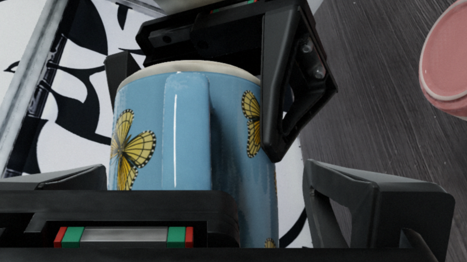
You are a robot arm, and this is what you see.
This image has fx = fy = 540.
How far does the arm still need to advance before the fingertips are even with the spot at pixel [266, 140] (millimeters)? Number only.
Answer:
45
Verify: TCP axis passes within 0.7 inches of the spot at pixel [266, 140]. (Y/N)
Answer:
N
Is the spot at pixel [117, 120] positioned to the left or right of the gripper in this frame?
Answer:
left
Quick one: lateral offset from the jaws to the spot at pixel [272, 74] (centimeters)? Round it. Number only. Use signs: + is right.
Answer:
+3
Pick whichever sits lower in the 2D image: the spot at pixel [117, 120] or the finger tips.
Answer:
the finger tips
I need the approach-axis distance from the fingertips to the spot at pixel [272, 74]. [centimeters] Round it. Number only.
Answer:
7
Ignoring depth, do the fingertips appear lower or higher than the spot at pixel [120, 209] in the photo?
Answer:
higher
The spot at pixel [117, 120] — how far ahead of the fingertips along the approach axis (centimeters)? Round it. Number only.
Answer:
6
